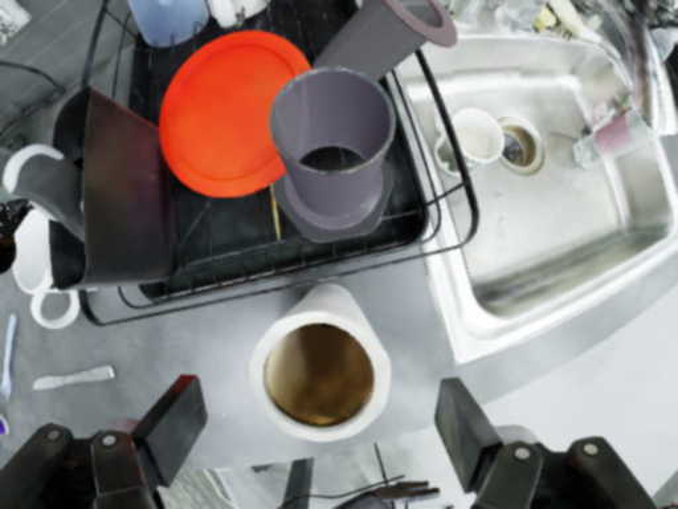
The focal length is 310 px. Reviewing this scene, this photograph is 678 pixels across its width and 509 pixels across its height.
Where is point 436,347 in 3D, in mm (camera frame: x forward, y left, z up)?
(307, -103, -98)

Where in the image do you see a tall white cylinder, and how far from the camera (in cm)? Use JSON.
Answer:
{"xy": [342, 373], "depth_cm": 15.8}

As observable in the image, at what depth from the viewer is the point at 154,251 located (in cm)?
22.1

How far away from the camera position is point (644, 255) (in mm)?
315

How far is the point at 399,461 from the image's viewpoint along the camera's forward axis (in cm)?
112.3

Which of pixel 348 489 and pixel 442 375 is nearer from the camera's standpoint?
pixel 442 375

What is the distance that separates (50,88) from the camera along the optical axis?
0.31 m

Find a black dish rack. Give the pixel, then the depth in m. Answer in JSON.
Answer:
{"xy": [432, 81], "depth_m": 0.197}

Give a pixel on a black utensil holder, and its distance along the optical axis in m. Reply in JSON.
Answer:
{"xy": [117, 158], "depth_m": 0.188}

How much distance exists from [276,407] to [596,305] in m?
0.42

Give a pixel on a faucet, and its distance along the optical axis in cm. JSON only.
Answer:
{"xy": [660, 118], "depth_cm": 14.5}

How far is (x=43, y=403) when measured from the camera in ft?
0.96

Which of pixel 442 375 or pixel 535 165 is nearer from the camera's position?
pixel 442 375

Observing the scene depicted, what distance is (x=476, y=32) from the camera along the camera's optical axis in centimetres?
33.5

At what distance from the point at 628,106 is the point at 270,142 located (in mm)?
642

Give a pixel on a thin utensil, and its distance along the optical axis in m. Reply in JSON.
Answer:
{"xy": [103, 373], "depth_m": 0.294}

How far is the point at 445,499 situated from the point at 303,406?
1576mm

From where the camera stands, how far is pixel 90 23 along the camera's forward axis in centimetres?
24.9

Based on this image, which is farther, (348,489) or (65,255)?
(348,489)

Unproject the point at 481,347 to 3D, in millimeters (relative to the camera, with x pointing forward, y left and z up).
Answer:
(301, -153, -101)

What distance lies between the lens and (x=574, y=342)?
0.31 m

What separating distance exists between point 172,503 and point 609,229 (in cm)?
203.1
